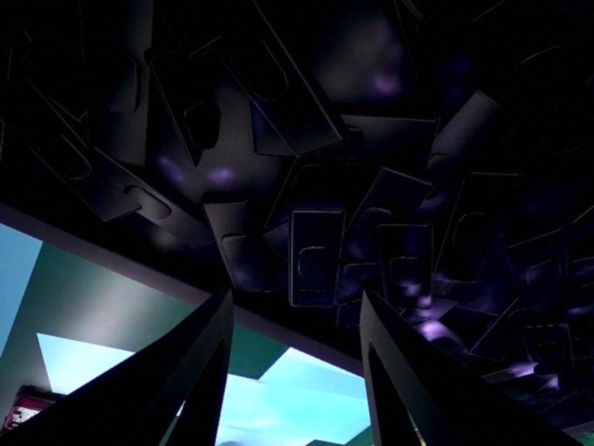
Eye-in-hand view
Input: how far away is the pale blue strip near 306,415 from the camera in this shot
Output: Estimated at 29.9 cm.
Input: Looking at this photo, what's the depth of the black block near 328,216?
Output: The camera is 10.5 cm from the black block near 328,216.
Input: If I'm looking through this camera, how far away is the spot at pixel 444,388?
Output: 6.2 cm.
Input: Determine whether the spot at pixel 460,185 is positioned at a distance of less than 5 cm from the camera. Return a boolean.
Output: False
Input: Who's closer to the camera, the spot at pixel 29,70 or the spot at pixel 523,215?
Output: I'd say the spot at pixel 29,70.
Input: From the viewpoint of this shot, is the spot at pixel 550,5 under 3 cm away? Return a boolean.
Output: False
Input: I want to know how far the spot at pixel 372,413 is from the camera.
Output: I'd estimate 9.9 cm.
Input: What's the camera's distance to the spot at pixel 544,100?
Output: Somewhere near 8.7 cm.
